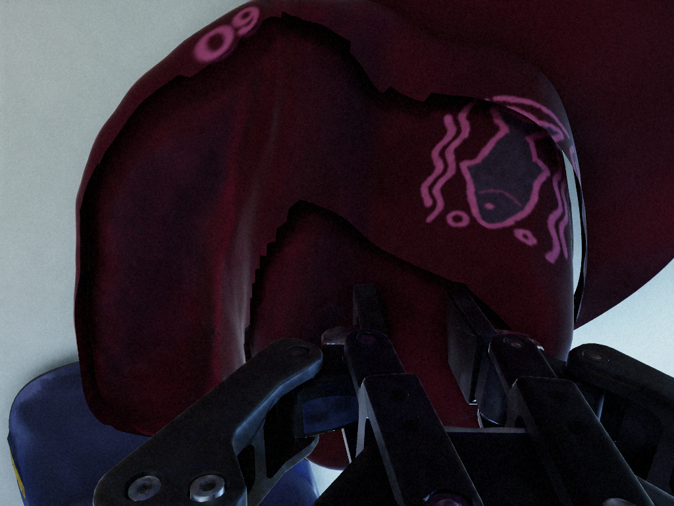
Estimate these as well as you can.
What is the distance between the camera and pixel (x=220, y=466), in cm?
Roughly 8.3 centimetres.

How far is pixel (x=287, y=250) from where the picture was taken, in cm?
Maybe 16.7 centimetres.

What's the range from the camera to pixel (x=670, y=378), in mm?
Roughly 112 millimetres from the viewpoint.

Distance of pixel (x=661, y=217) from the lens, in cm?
Its depth is about 20.6 centimetres.

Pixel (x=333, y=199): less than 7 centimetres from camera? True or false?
false

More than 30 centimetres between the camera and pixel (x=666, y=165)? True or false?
false

